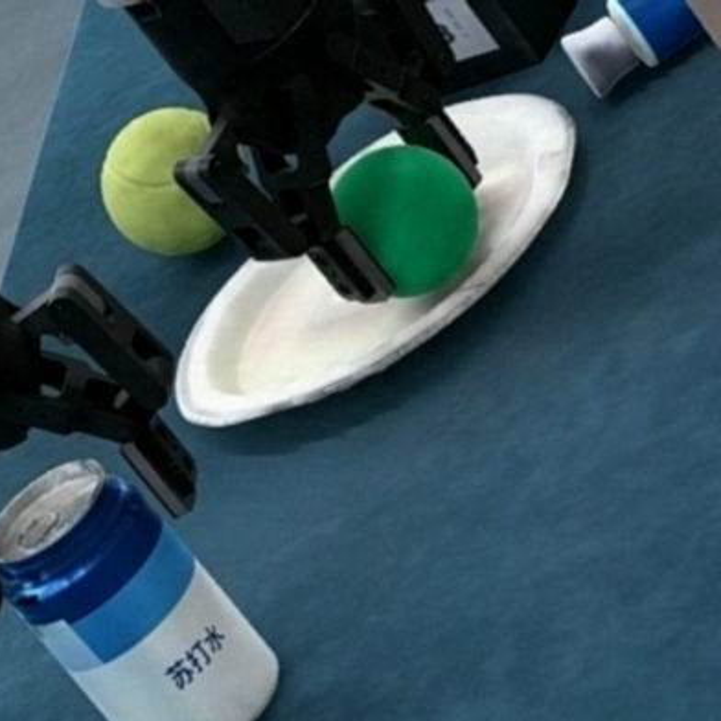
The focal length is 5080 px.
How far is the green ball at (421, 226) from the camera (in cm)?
210.0
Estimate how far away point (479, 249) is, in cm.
212.4
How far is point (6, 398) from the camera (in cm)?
187.4
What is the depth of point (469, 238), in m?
2.099
